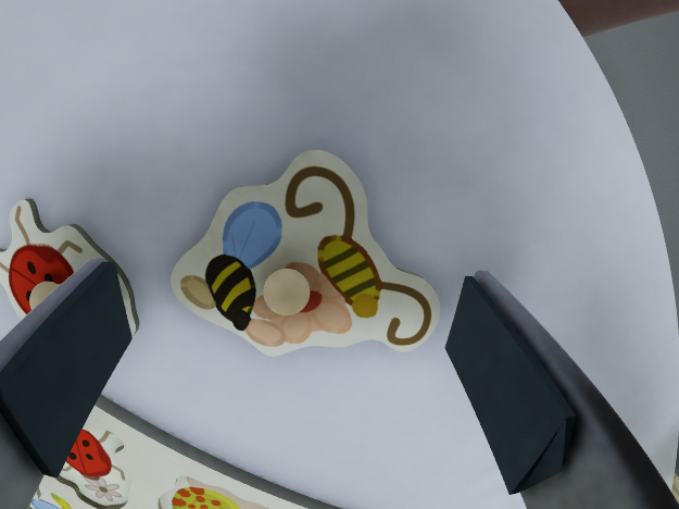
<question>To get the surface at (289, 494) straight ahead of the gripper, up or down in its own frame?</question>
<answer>down</answer>
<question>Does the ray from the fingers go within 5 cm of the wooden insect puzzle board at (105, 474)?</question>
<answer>no</answer>
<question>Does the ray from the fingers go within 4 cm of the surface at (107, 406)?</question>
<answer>no</answer>
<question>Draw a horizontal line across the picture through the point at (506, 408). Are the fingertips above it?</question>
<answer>yes</answer>
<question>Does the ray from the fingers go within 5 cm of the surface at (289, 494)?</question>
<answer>no</answer>
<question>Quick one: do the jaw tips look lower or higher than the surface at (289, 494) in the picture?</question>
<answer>higher</answer>
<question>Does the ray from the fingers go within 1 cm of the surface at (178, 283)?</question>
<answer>no</answer>
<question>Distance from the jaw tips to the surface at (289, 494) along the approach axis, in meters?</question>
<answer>0.009 m</answer>
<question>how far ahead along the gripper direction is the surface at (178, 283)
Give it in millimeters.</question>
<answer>23 mm</answer>
